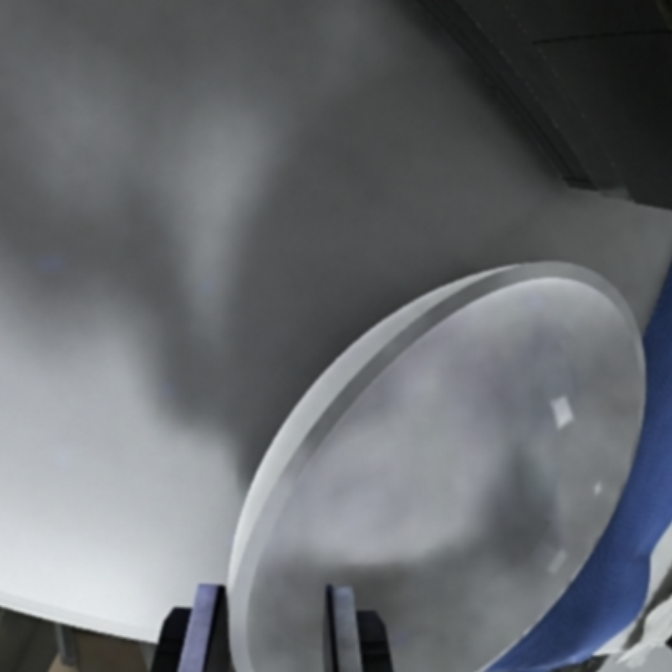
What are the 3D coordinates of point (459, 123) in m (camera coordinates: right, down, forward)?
(0.039, -0.067, 0.150)

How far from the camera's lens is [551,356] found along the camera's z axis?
0.167 meters

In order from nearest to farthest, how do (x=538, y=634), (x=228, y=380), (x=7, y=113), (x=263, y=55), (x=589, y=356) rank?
(x=7, y=113)
(x=263, y=55)
(x=228, y=380)
(x=589, y=356)
(x=538, y=634)

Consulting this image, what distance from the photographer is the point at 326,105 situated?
127 millimetres

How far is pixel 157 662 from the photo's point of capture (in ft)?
0.281

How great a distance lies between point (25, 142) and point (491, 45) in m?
0.124

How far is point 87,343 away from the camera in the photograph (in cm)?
11.3

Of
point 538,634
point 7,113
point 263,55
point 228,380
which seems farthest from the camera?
point 538,634

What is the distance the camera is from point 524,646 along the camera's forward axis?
257 mm

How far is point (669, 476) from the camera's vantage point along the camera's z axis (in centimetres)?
34.3

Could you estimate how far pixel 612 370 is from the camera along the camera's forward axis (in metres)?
0.161

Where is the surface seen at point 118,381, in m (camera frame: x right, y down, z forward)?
(-0.054, 0.011, 0.120)

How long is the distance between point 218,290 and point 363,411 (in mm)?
53

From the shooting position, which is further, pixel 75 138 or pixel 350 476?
pixel 350 476

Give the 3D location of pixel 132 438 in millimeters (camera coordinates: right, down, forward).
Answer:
(-53, 26, 125)

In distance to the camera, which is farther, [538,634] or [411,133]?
[538,634]

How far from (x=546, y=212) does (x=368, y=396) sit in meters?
0.102

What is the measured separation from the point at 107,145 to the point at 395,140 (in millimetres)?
78

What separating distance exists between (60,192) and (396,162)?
0.296 feet

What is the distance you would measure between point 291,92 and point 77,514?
0.125 metres

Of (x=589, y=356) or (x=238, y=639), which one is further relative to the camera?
(x=589, y=356)

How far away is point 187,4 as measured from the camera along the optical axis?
0.102 metres

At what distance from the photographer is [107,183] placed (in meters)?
0.106
